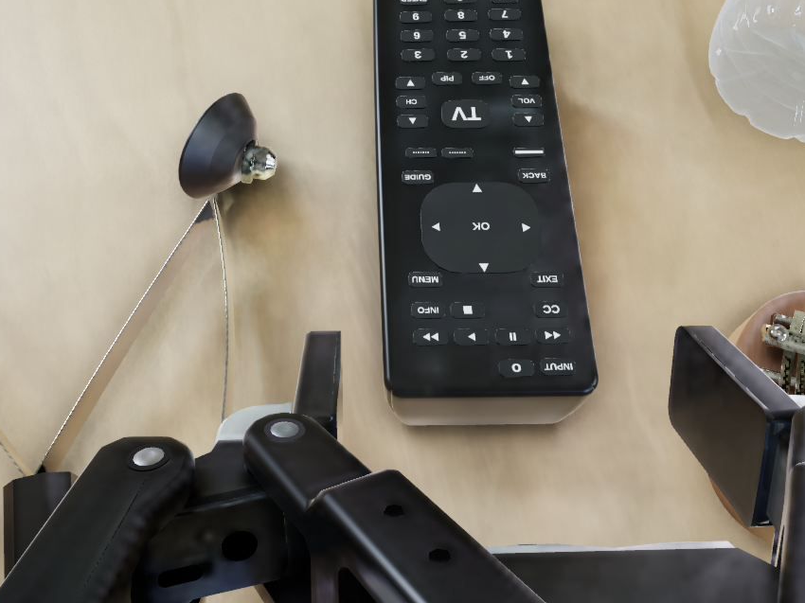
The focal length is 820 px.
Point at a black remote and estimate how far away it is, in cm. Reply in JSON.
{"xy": [456, 115], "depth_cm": 24.2}
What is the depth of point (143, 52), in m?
0.288
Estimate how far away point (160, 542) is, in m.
0.109
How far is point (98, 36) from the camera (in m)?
0.291
